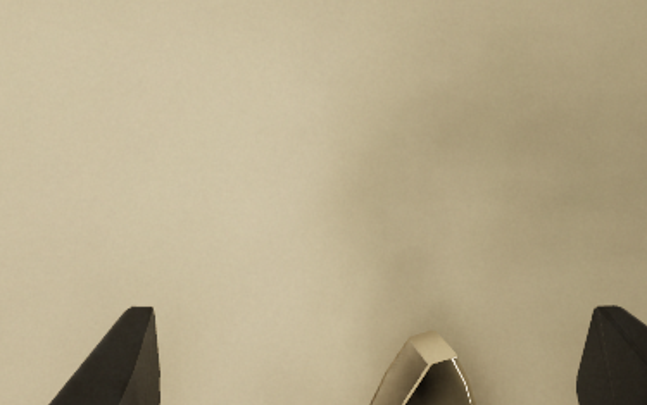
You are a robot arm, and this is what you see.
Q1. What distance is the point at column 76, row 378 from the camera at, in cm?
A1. 9.7 centimetres

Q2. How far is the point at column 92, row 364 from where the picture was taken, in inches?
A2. 3.9 inches

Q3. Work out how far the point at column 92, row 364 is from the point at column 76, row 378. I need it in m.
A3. 0.003 metres

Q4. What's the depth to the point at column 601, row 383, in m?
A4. 0.117 metres

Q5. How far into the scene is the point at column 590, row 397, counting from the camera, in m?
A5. 0.121 metres

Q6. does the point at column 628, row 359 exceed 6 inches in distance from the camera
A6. no

